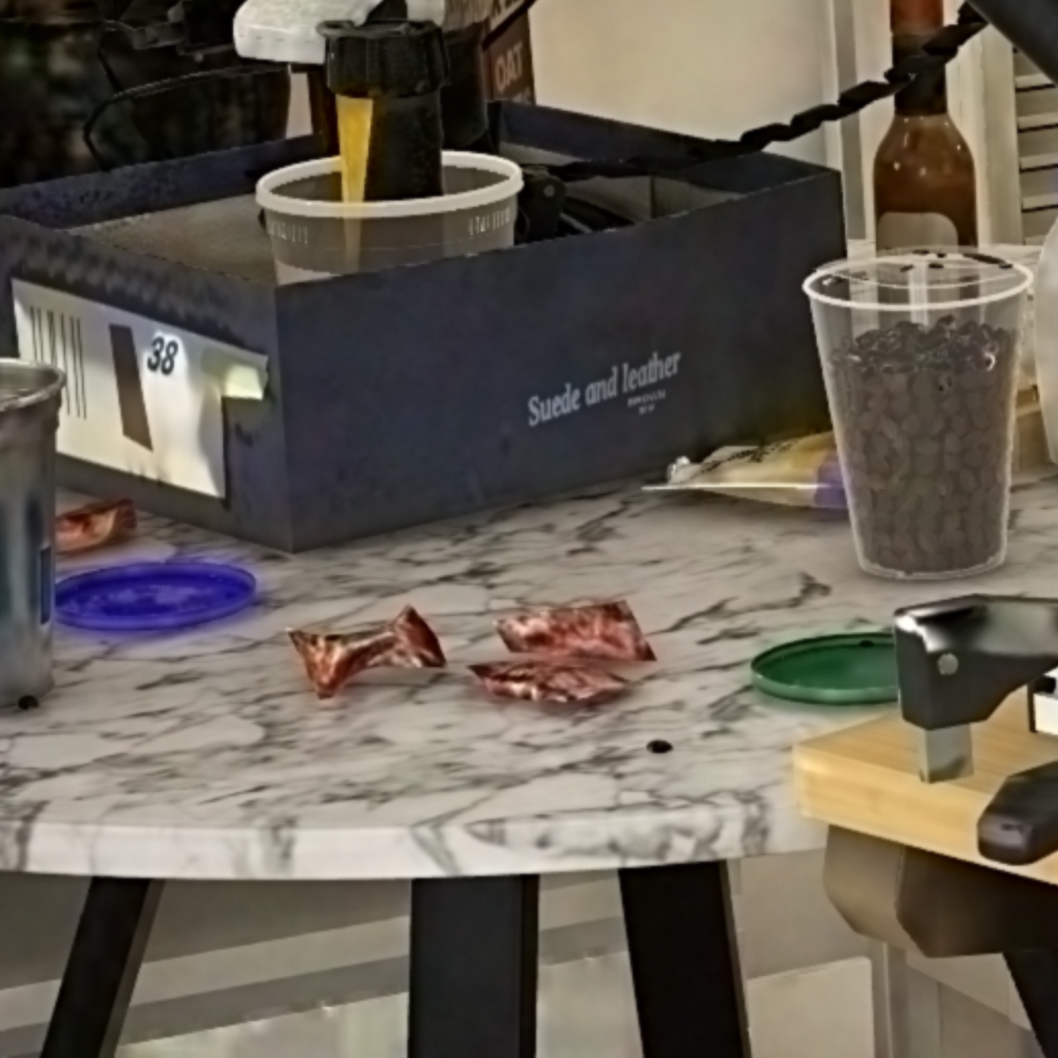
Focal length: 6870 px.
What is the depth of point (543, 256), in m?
2.976
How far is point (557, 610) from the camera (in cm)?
274.0
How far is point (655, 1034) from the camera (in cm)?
336.2
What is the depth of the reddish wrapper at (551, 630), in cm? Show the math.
Physical span: about 5.8 cm
Opposite edges: (495, 630), (640, 630)
Span in pixels = 640 - 495 = 145 px
Depth = focal length * physical span / span in pixels = 6870 * 5.8 / 145 = 274.8 cm
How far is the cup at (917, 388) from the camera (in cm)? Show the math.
Physical span: about 14.4 cm
Opposite edges: (917, 246), (917, 578)
Span in pixels = 578 - 246 = 332 px
Depth = focal length * physical span / span in pixels = 6870 * 14.4 / 332 = 298.0 cm
